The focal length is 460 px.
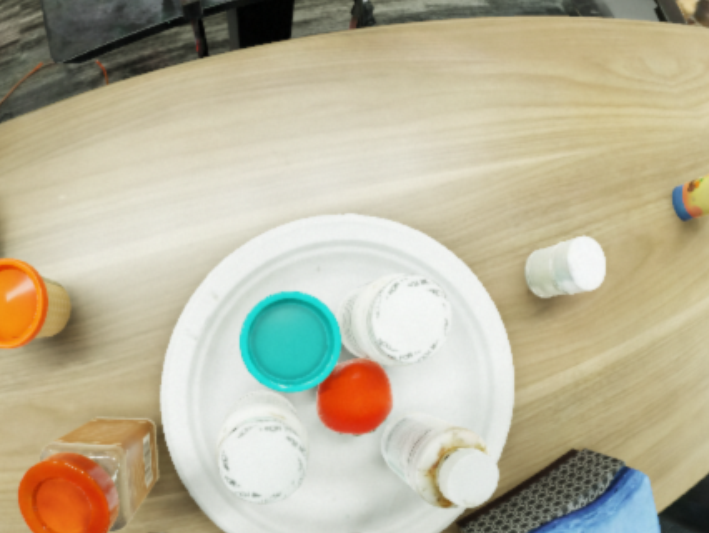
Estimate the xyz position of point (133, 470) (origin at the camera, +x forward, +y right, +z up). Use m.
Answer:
(0.195, -0.106, -0.102)

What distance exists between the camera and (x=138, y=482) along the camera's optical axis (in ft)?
0.662

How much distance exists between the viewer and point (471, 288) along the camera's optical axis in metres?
0.284

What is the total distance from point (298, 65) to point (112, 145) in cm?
14.1

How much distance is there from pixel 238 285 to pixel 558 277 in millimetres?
198

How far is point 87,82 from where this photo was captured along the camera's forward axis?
1.299 meters

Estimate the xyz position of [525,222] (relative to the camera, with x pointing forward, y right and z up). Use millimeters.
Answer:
(324, 125, 32)

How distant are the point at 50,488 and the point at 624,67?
21.13 inches

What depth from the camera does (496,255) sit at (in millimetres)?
315

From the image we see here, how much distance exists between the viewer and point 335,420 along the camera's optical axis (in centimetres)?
24.1

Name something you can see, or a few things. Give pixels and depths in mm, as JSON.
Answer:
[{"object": "red toy", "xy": [366, 403], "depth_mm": 238}]

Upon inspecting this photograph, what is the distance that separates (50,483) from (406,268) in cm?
22.6

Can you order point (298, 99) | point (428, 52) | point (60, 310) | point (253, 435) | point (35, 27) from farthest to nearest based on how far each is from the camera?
point (35, 27) > point (428, 52) > point (298, 99) > point (60, 310) > point (253, 435)

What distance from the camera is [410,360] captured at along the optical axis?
0.205 metres

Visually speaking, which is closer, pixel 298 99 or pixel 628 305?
pixel 298 99

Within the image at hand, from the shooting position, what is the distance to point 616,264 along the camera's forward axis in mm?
339

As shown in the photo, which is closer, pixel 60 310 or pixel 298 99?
pixel 60 310

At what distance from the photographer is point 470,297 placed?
11.15 inches
